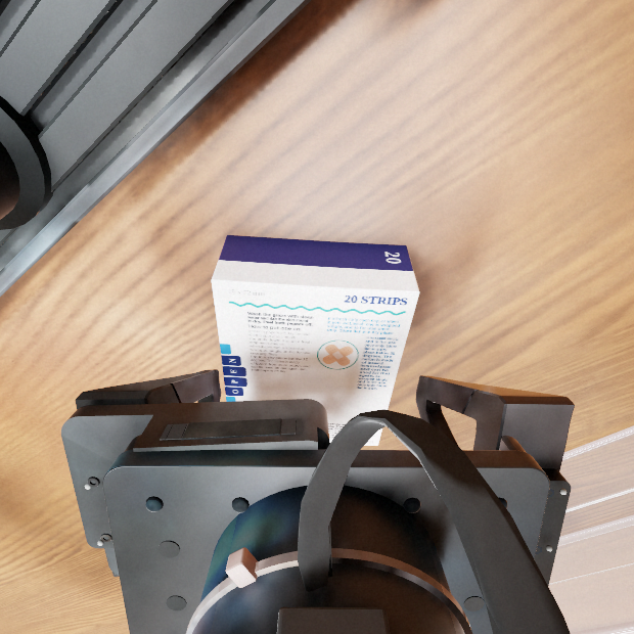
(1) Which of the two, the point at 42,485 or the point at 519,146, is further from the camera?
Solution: point at 42,485
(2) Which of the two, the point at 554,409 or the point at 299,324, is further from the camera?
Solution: point at 299,324
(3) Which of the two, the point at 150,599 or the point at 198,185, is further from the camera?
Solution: point at 198,185
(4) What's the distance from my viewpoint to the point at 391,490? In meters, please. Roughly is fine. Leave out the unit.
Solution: 0.10
